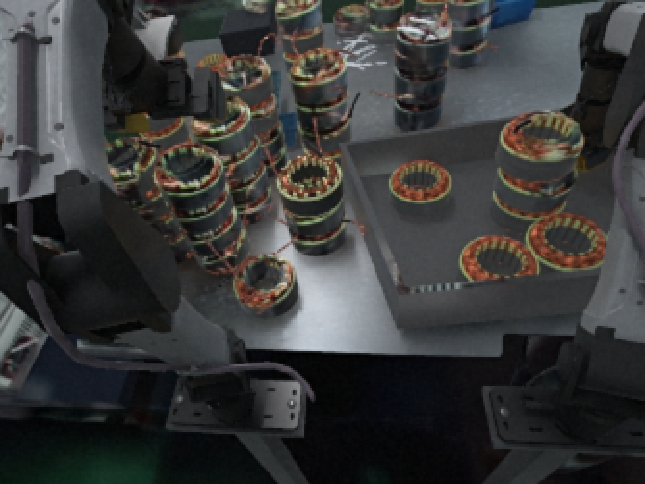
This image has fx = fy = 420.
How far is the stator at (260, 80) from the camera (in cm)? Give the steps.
Physical size ≈ 10.1 cm
Opposite edges: (245, 56), (271, 97)
Size in the image = sqrt((271 - 245)^2 + (97 - 56)^2) = 49 px
Depth = focal length * physical size / size in the image = 420 * 10.1 / 49 = 86.6 cm
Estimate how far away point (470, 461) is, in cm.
115.9
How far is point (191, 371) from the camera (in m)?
0.45
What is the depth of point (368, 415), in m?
1.29
